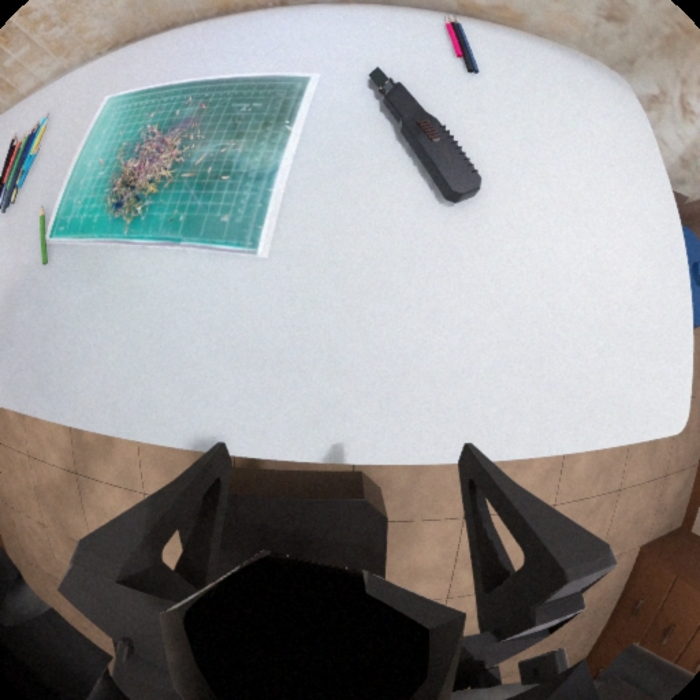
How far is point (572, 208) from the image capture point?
0.273 metres

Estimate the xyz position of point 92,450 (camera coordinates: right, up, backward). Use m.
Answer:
(-1.054, -0.411, -1.005)

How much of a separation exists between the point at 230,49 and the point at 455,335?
0.443 metres

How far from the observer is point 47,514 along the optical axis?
1.000m

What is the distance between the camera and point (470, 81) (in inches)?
10.76

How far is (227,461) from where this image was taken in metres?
0.128

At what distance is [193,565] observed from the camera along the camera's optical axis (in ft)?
0.318

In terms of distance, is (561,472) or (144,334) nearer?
(144,334)

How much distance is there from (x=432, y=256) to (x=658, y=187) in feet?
1.292

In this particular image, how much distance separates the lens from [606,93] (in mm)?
275

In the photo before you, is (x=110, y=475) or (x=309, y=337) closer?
(x=309, y=337)

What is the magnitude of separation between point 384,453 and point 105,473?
1.323m

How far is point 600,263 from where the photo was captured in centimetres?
27.3

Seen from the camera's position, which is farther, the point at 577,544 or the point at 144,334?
the point at 144,334

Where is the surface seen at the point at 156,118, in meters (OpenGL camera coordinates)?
(-0.227, 0.272, -0.269)

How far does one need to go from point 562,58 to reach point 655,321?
40.9cm

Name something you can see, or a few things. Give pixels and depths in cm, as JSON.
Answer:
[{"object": "green cutting mat", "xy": [265, 126], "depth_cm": 27.0}, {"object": "black utility knife", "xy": [446, 177], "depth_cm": 25.1}]

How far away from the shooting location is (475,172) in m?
0.251
